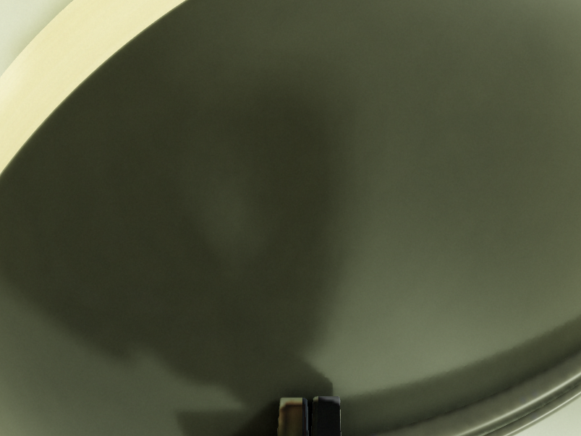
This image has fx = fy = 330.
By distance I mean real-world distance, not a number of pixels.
[request] How far are point 572,84 and point 338,431 from each other? Tell me briefly.
[reply] approx 0.128 m
[request] Distance, point 150,149 to point 460,421? Tell me briefly.
[reply] Somewhere around 0.123 m.
[request] Camera distance of point 338,431? Tell me briefly.
[reply] Estimated at 0.070 m.
[request] Has point 150,149 got more than 0.029 m of space between it and the camera? (Y/N)
[reply] Y
[request] Under 0.04 m from the camera, point 524,309? (Y/N)
[reply] N
[request] What's the z-distance of point 471,352 from the camera? Tell me briefly.
[reply] Roughly 0.088 m from the viewpoint.
[request] What distance is there between point 524,309 and point 256,314? Tell me briefly.
[reply] They're about 0.087 m apart.
[request] What distance is point 256,314 from the camera at? Tell me briefly.
[reply] Somewhere near 0.080 m.
